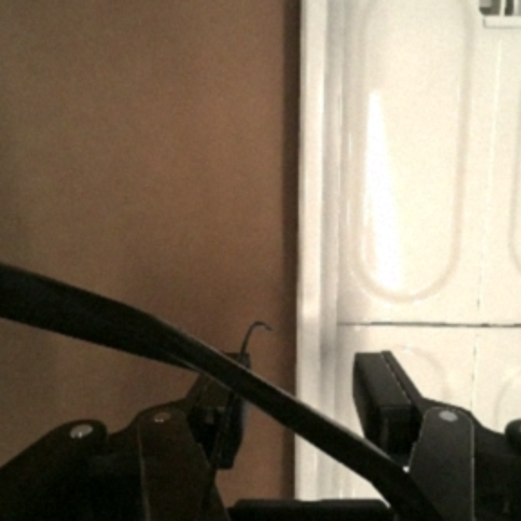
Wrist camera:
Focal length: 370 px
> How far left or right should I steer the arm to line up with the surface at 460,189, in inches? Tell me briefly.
3.4 inches to the right.
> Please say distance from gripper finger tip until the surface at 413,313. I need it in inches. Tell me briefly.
Something like 3.3 inches.
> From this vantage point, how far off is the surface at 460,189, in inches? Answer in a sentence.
The camera is 8.0 inches from the surface at 460,189.
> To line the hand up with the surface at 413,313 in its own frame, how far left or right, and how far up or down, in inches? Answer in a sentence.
Aligning the claw with the surface at 413,313 in gripper coordinates takes 2.5 inches to the right and 0.4 inches up.
